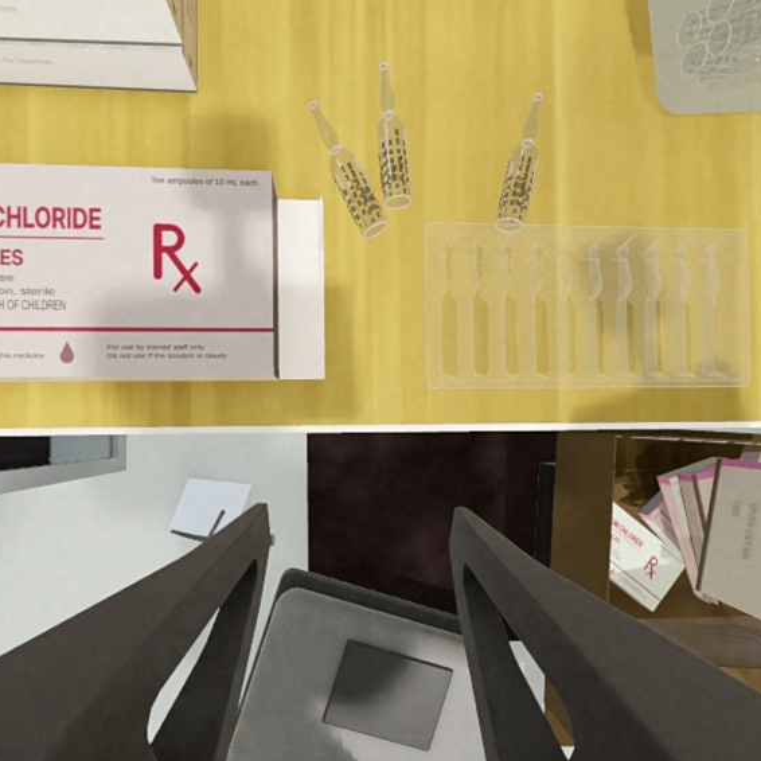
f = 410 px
What's the along-axis gap between the gripper tips and the clear plastic vial tray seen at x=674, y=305, in centimeters?
Answer:
16.7
Is the clear plastic vial tray right of the gripper or left of it?
Answer:
right
how far r the fingers from the glass vial seen at x=514, y=196
Report lengths in centimeters.
Answer:
22.1
